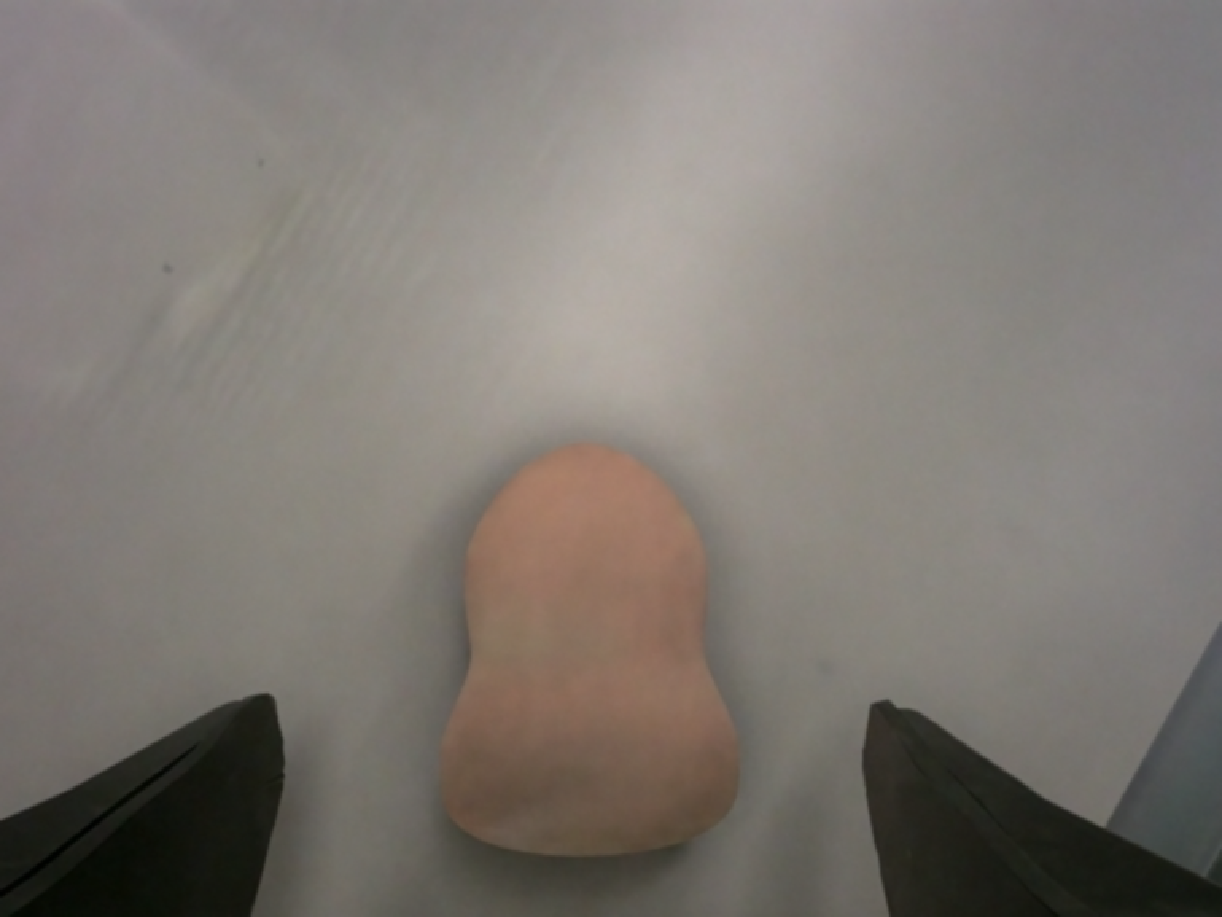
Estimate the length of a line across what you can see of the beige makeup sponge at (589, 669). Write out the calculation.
Physical size ≈ 5.3 cm
Edge pixels: (589, 442), (589, 854)
Size in the image = 854 - 442 = 412 px
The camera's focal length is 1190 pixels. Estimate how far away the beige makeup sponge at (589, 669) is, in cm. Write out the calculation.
Distance = focal length * physical size / size in the image = 1190 * 5.3 / 412 = 15.3 cm
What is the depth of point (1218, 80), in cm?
18.5
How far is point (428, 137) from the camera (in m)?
0.186
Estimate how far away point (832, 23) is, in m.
0.186
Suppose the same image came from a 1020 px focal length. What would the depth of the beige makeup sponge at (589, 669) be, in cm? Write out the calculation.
Distance = focal length * physical size / size in the image = 1020 * 5.3 / 412 = 13.1 cm
